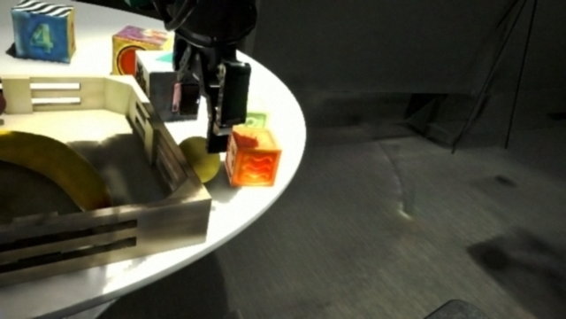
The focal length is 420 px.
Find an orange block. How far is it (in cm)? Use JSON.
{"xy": [248, 159], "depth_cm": 48.5}
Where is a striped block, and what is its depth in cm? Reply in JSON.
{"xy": [54, 25], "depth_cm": 66.9}
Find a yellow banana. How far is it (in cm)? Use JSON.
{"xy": [88, 182], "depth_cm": 38.8}
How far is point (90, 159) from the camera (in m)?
0.47
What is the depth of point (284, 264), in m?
1.45
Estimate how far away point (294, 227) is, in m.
1.64
